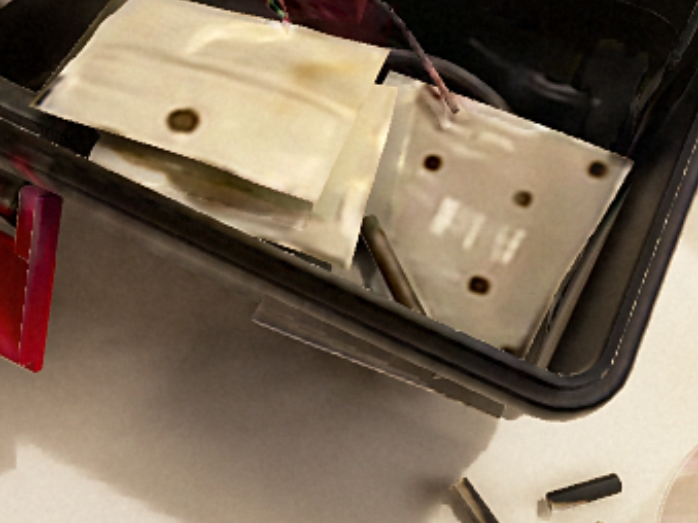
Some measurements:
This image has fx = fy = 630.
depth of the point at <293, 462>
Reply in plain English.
The distance from the camera to the point at <293, 462> is 197 millimetres.
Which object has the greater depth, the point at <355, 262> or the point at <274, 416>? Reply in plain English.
As for the point at <355, 262> and the point at <274, 416>, the farther away is the point at <274, 416>.
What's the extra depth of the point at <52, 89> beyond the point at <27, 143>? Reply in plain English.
Relative to the point at <27, 143>, the point at <52, 89> is further back by 26 millimetres.
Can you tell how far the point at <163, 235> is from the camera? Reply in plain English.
The point at <163, 235> is at a depth of 144 millimetres.
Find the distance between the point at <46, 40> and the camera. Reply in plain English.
The camera sees the point at <46, 40> at a depth of 230 millimetres.
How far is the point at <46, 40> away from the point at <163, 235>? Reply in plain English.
The real-world distance between the point at <46, 40> and the point at <163, 235> is approximately 121 millimetres.
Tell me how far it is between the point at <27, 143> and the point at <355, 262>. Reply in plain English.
As the crow flies, the point at <27, 143> to the point at <355, 262> is 79 millimetres.
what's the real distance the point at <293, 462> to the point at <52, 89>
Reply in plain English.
The estimated distance from the point at <52, 89> to the point at <293, 462> is 122 millimetres.
